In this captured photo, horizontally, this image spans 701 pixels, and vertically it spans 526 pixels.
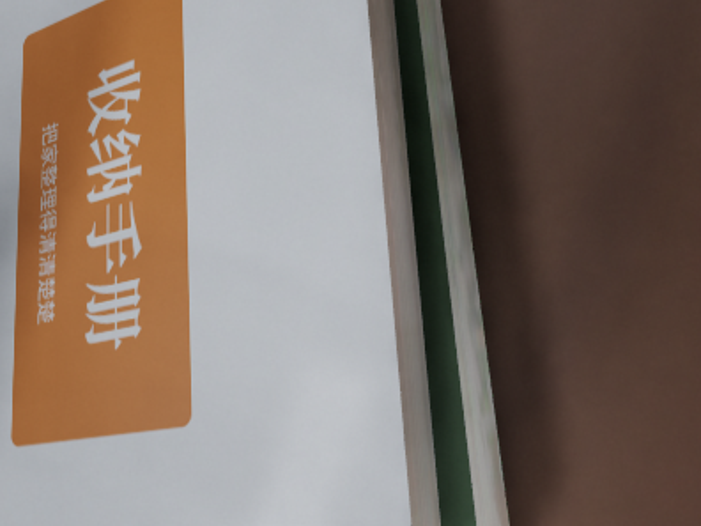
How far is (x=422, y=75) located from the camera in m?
0.196

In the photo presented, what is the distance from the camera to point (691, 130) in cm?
17.4

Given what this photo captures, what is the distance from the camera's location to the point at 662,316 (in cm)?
17.0

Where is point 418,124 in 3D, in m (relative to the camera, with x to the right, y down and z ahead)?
(0.016, -0.032, 0.194)

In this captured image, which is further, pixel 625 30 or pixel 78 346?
pixel 78 346

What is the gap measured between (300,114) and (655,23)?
0.257 feet

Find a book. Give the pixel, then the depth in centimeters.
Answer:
(487, 519), 17.2 centimeters

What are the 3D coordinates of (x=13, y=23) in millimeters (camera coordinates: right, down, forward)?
(-99, -70, 245)

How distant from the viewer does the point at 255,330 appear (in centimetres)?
18.1

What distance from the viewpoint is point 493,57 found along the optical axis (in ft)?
0.654

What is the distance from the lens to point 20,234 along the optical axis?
0.225 metres

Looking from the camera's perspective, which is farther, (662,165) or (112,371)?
(112,371)

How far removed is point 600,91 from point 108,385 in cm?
13.1

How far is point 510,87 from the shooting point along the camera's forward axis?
0.642ft

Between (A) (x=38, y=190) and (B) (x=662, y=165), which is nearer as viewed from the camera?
(B) (x=662, y=165)

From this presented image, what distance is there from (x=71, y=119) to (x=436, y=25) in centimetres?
9.9

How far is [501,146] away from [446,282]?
3.6 centimetres

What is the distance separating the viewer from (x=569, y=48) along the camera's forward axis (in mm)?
190
